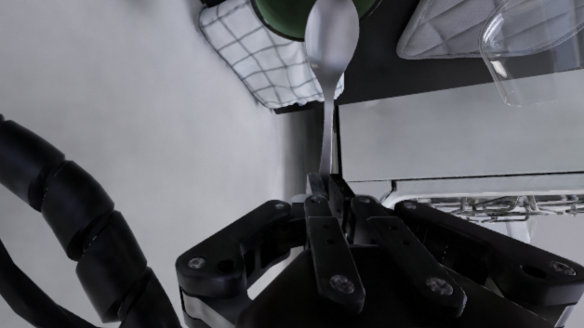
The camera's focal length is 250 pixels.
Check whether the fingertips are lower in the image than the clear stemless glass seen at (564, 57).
yes
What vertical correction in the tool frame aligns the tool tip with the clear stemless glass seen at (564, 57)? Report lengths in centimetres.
up 8.3
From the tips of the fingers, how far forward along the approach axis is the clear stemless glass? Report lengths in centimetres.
9.1
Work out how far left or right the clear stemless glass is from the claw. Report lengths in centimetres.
right 21.0
